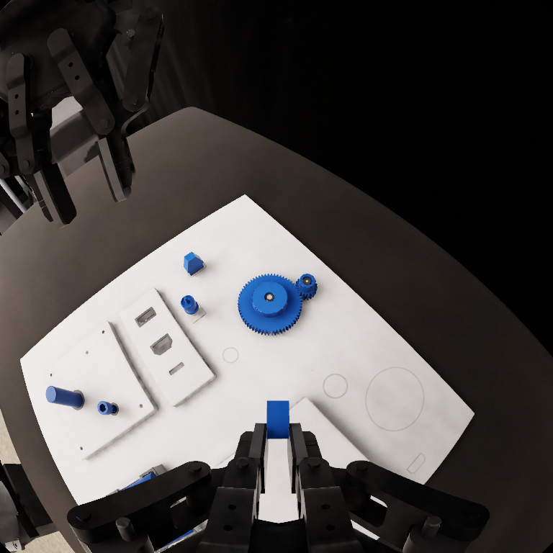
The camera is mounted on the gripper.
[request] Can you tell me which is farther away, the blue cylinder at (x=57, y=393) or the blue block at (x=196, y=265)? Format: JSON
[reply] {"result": "blue block"}
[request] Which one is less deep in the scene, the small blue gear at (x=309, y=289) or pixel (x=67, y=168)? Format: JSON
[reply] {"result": "small blue gear at (x=309, y=289)"}
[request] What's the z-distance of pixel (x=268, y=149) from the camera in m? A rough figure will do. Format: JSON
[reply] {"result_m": 0.40}
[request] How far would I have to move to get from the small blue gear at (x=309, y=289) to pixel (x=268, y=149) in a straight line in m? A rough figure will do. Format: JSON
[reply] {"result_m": 0.28}
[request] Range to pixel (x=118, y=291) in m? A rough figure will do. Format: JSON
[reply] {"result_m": 0.27}
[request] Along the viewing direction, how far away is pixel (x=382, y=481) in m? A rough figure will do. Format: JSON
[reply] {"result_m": 0.07}
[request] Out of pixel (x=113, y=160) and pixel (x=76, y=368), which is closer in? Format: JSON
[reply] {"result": "pixel (x=113, y=160)"}
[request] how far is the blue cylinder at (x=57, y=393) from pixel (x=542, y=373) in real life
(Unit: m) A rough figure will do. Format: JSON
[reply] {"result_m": 0.56}
